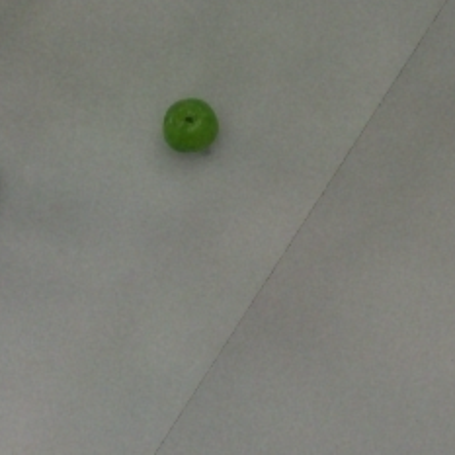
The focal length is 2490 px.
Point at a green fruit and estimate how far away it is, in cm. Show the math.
Location: (192, 122)
Endpoints: (162, 124), (218, 124)
Size in pixels = 218 - 162 = 56 px
Physical size ≈ 8.4 cm
Depth = focal length × physical size / size in pixels = 2490 × 8.4 / 56 = 373.5 cm
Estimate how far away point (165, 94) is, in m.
3.798
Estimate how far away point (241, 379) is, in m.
3.506
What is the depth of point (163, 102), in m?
3.789
